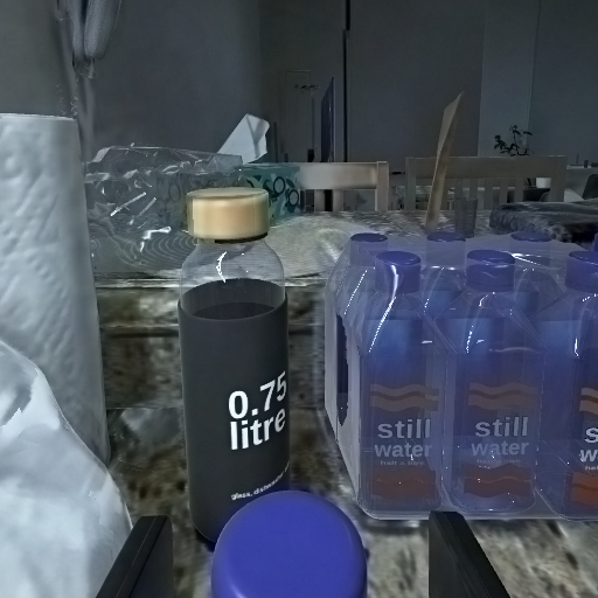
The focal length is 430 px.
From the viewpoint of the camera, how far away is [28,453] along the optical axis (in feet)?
0.688

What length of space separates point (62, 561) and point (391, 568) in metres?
0.199

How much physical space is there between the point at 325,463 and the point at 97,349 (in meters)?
0.204

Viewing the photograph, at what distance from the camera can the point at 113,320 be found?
418mm

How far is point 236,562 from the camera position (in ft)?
0.314

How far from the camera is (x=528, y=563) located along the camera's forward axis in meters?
0.311

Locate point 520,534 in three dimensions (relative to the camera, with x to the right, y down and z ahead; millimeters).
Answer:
(146, 142, 329)

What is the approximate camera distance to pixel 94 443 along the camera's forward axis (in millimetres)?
351

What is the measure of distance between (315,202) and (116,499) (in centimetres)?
78.5

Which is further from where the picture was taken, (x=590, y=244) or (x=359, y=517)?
(x=590, y=244)

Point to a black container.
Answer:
[234, 419]

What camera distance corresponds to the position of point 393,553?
0.318m

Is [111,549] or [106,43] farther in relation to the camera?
[106,43]

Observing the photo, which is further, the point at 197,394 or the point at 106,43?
the point at 106,43

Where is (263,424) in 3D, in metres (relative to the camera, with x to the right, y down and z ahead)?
(-0.023, 0.068, 0.293)

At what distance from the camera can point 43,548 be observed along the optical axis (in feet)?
0.609

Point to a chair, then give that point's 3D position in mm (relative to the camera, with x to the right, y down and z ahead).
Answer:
(536, 169), at (652, -386, 1126)

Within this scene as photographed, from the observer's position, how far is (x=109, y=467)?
0.386 metres

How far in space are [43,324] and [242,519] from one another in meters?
0.240
